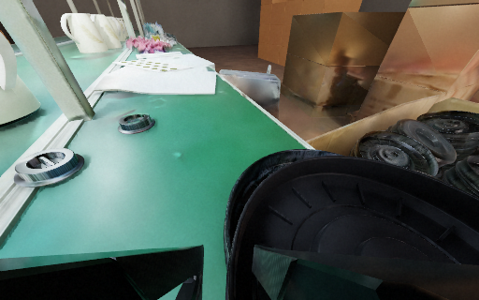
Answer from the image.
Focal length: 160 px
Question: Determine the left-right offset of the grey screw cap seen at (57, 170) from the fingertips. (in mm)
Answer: Maybe 198 mm left.

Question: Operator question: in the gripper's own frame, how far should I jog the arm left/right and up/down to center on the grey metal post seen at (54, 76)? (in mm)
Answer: Shift 281 mm left and 185 mm up.

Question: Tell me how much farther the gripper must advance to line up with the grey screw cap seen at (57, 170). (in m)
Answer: 0.104 m forward.

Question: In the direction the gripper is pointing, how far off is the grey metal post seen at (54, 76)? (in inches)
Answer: 6.2 in ahead.

